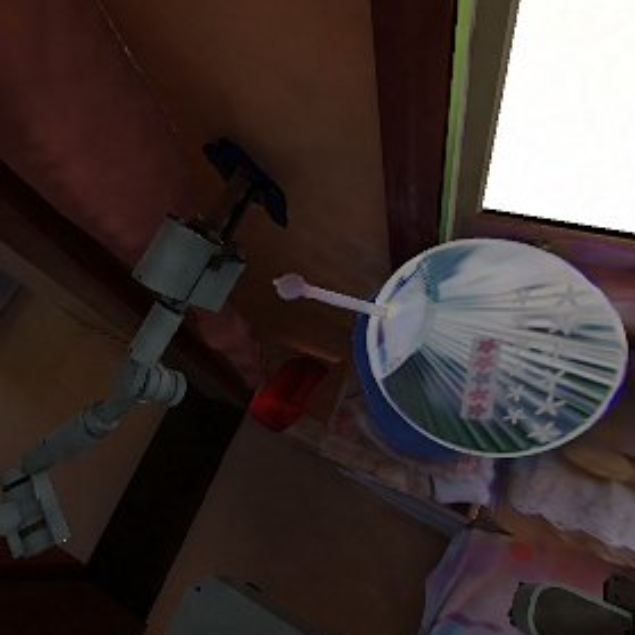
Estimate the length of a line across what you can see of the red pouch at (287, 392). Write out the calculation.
Real span ≈ 21.1 cm
Edge pixels: (264, 425), (313, 359)
Span in pixels = √((313 − 264)² + (425 − 359)²) = 82 px
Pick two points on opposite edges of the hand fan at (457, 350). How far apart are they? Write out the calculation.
Real span ≈ 26.6 cm
Edge pixels: (437, 245), (478, 454)
Span in pixels = √((478 − 437)² + (454 − 245)²) = 213 px
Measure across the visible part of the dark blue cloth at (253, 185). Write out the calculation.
Real span ≈ 14.9 cm
Edge pixels: (211, 143), (288, 220)
Span in pixels = √((288 − 211)² + (220 − 143)²) = 109 px
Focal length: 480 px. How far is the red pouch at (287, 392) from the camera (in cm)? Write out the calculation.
Depth = focal length × real span ÷ span in pixels = 480 × 21.1 ÷ 82 = 123.5 cm
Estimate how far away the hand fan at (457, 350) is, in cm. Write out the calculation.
Depth = focal length × real span ÷ span in pixels = 480 × 26.6 ÷ 213 = 59.9 cm
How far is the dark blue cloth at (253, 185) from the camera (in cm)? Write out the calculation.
Depth = focal length × real span ÷ span in pixels = 480 × 14.9 ÷ 109 = 65.6 cm
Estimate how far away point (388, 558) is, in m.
1.429
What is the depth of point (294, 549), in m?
1.515
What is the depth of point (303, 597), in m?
1.448
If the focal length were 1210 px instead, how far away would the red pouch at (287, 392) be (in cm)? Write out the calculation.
Depth = focal length × real span ÷ span in pixels = 1210 × 21.1 ÷ 82 = 311.4 cm
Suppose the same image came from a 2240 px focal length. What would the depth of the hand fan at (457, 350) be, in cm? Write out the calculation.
Depth = focal length × real span ÷ span in pixels = 2240 × 26.6 ÷ 213 = 279.7 cm
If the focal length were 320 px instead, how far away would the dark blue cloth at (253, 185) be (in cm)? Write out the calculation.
Depth = focal length × real span ÷ span in pixels = 320 × 14.9 ÷ 109 = 43.7 cm
